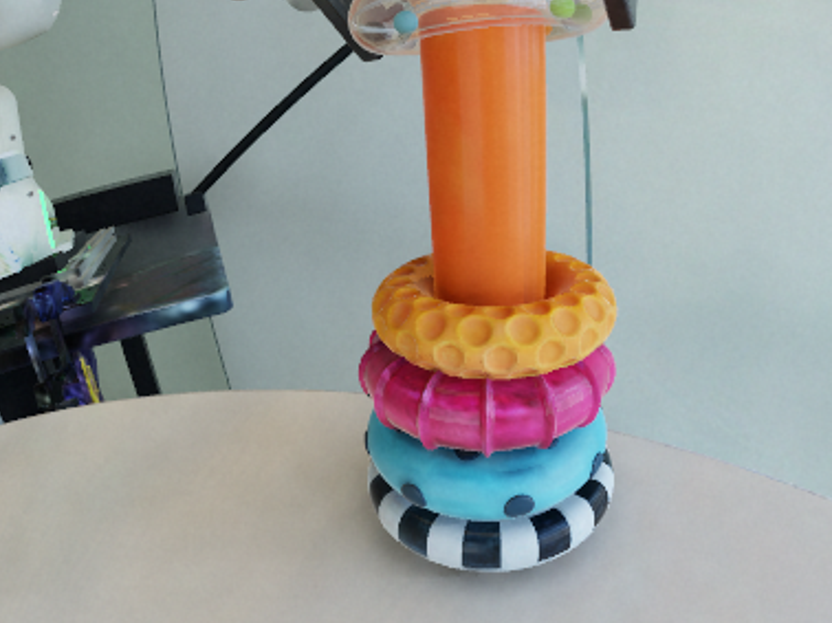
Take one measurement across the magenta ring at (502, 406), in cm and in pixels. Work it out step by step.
True size ≈ 8.2 cm
Edge pixels: (363, 390), (600, 403)
Apparent size = √((600 − 363)² + (403 − 390)²) = 237 px
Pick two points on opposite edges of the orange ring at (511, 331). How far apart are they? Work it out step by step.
True size ≈ 8.1 cm
Edge pixels: (372, 317), (616, 313)
Apparent size = √((616 − 372)² + (317 − 313)²) = 244 px
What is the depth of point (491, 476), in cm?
17.4
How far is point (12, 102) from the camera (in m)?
0.47
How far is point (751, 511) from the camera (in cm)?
20.3
